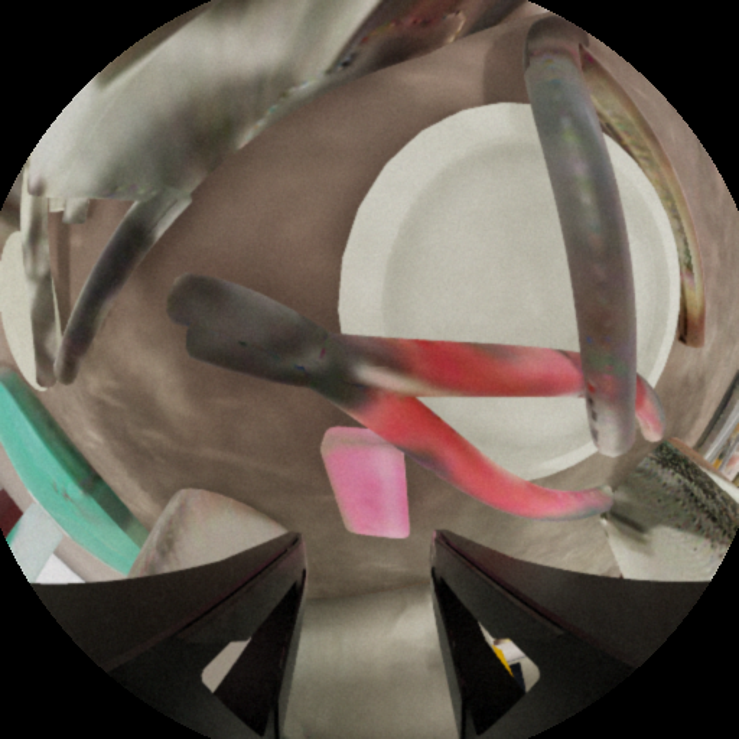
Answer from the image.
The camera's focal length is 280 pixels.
distance camera the pink block at (357,466)
Give it in centimetres.
Answer:
6.6 cm
From this vantage point, how far off is the red pliers at (383,406) (centimetres)?
Answer:
4.9 cm
Is point (396,596) further back in the scene than point (511,277)?
Answer:
Yes
